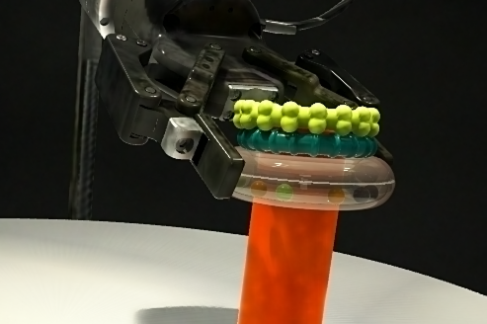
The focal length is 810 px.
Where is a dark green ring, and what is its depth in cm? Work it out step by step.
Position in the image: (362, 147)
Opposite edges: (237, 138), (377, 148)
Apparent size = sqrt((377 - 237)^2 + (148 - 138)^2) = 140 px
True size ≈ 6.4 cm
Distance from the camera = focal length * true size / apparent size = 810 * 6.4 / 140 = 37.0 cm
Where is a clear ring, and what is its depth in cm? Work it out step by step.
Position in the image: (356, 193)
Opposite edges: (241, 175), (395, 186)
Apparent size = sqrt((395 - 241)^2 + (186 - 175)^2) = 154 px
True size ≈ 6.9 cm
Distance from the camera = focal length * true size / apparent size = 810 * 6.9 / 154 = 36.3 cm
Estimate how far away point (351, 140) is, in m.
0.353
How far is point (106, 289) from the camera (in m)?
0.774
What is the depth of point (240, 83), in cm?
41.1
